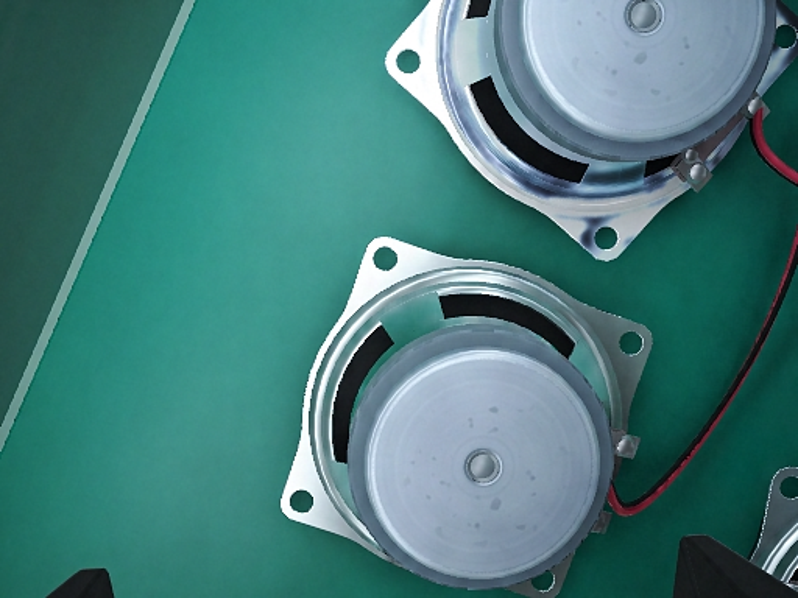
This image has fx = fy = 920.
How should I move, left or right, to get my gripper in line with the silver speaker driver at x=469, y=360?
Easy: right.

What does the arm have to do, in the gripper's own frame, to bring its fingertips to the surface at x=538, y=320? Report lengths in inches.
It's 1.3 in right, 0.4 in down and 3.4 in forward in the gripper's frame.

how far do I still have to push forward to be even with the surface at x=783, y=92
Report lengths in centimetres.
Estimated 10.3 cm.

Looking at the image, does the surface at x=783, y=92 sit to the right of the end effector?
Yes.

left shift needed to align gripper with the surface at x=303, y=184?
Yes.

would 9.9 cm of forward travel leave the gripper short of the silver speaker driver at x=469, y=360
No.

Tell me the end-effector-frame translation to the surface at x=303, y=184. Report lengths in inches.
The fingertips will meet the surface at x=303, y=184 after a gripper-frame move of 0.6 in left, 0.6 in up and 3.9 in forward.

